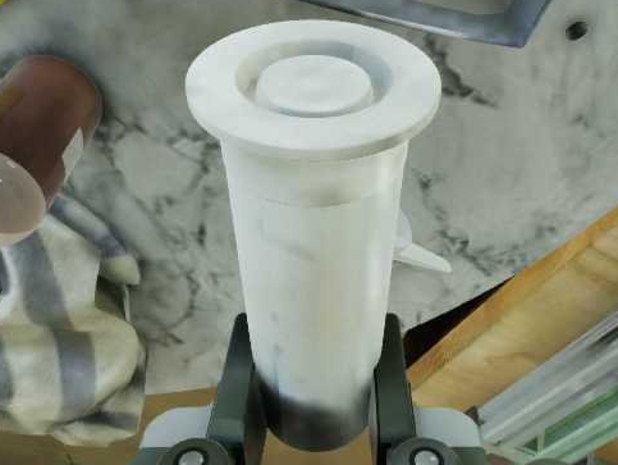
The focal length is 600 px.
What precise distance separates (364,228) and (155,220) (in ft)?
1.068

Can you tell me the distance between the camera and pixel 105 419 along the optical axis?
1.517 ft

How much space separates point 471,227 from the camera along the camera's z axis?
1.253 ft

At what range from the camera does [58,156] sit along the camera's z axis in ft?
0.937

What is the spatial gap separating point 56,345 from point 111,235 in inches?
3.04

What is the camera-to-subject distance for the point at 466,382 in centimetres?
54.0

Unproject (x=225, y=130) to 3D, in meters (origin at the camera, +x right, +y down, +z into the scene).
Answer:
(-0.010, -0.012, 0.073)

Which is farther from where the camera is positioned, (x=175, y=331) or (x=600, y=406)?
(x=600, y=406)

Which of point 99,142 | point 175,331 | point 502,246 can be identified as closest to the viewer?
point 99,142

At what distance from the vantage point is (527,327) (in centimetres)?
48.6

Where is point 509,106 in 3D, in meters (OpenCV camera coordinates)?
(0.110, -0.068, 0.326)

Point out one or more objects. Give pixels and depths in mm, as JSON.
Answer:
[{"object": "whitish cylindrical container", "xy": [329, 96], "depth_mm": 81}]

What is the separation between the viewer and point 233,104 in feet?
0.254

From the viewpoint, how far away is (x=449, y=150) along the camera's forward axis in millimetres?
346

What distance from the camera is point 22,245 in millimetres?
357

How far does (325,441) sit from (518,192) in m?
0.276

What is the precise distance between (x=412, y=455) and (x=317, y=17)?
0.821ft
